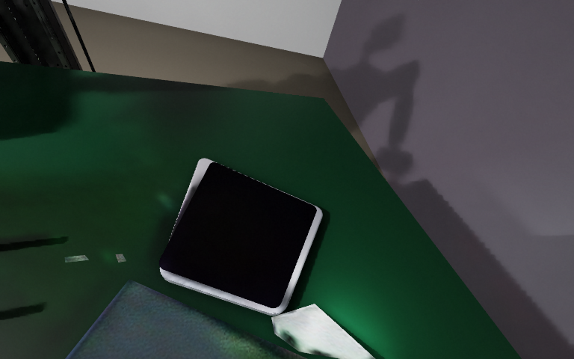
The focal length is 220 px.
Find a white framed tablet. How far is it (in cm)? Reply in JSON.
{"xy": [248, 223], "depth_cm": 23.2}
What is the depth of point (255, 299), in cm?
18.9
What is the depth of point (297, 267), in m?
0.214
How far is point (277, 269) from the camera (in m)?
0.208
